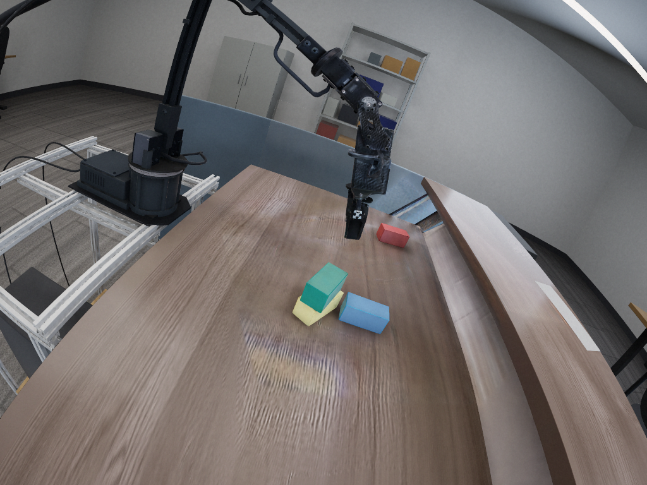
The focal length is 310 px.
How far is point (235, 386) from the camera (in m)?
0.259
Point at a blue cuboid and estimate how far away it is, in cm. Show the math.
Pixel: (373, 321)
Endpoints: (341, 305), (388, 321)
Size in the image = √((388 - 341)² + (321 - 305)²) = 50 px
Physical size ≈ 6.6 cm
Depth = focal length × physical size / size in the image = 310 × 6.6 / 50 = 40.9 cm
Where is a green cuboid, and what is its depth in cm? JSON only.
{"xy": [316, 298], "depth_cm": 33.8}
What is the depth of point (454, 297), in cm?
51.4
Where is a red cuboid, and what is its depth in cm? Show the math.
Pixel: (385, 233)
Endpoints: (377, 231), (407, 240)
Size in the image = √((407 - 377)² + (240 - 231)²) = 31 px
Physical size ≈ 6.7 cm
Depth = focal length × physical size / size in the image = 310 × 6.7 / 31 = 67.0 cm
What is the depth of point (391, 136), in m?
0.351
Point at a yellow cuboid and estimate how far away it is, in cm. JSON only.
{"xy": [298, 311], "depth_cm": 36.2}
